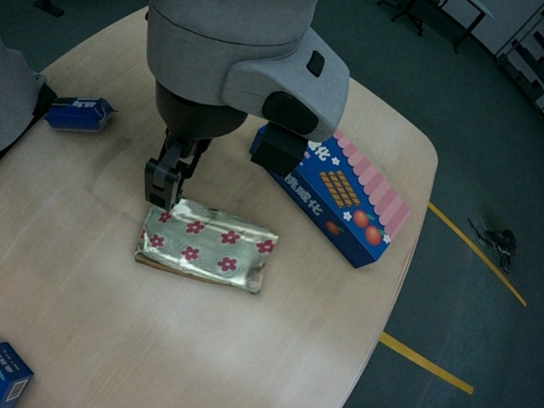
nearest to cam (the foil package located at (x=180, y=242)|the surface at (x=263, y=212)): the foil package located at (x=180, y=242)
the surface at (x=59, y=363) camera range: 20 cm
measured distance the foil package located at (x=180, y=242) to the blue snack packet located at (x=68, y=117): 23 cm
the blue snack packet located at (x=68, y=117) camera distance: 27 cm
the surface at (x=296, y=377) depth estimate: 26 cm
